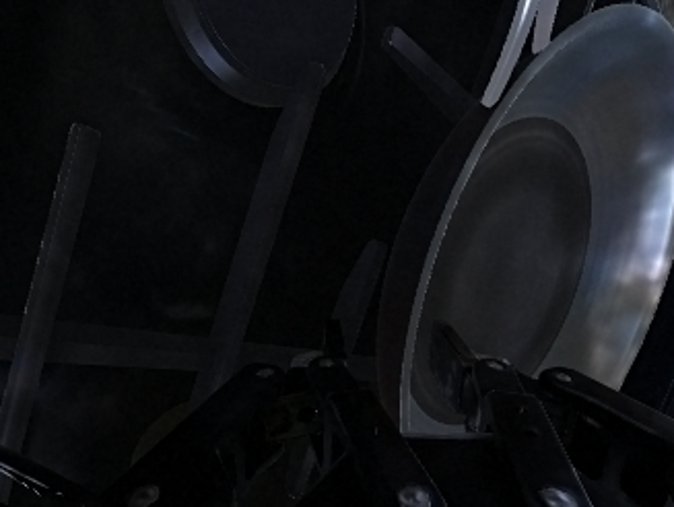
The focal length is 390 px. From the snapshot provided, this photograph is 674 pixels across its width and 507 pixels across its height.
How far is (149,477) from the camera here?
0.224ft

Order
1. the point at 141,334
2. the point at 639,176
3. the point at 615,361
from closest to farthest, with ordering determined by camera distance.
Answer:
the point at 141,334 < the point at 639,176 < the point at 615,361

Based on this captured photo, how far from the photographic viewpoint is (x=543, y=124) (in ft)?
0.727

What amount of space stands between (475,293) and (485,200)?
0.052 m

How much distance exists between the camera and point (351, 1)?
174 millimetres

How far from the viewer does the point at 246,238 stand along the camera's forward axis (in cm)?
14.5

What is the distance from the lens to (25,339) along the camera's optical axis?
0.336ft

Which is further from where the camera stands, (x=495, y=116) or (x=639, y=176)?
(x=639, y=176)

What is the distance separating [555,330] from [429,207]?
218 millimetres

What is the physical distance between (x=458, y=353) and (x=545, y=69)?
0.145 meters

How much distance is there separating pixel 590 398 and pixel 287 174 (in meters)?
0.115

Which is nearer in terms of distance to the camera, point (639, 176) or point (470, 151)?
point (470, 151)

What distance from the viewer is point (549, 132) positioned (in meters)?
0.227

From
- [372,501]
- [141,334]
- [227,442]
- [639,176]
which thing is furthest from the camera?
[639,176]

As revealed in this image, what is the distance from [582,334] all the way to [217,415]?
310 mm

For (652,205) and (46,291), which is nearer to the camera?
(46,291)

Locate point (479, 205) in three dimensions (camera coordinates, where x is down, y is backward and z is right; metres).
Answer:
(-0.023, -0.203, 0.073)

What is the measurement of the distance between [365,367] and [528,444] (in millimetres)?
119

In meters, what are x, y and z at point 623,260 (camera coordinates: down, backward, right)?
(0.008, -0.296, 0.215)

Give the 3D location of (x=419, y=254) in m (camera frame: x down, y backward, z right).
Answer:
(0.001, -0.134, 0.028)

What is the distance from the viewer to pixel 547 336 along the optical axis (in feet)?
0.941

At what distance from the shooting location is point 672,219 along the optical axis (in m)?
0.274

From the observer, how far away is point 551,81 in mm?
206
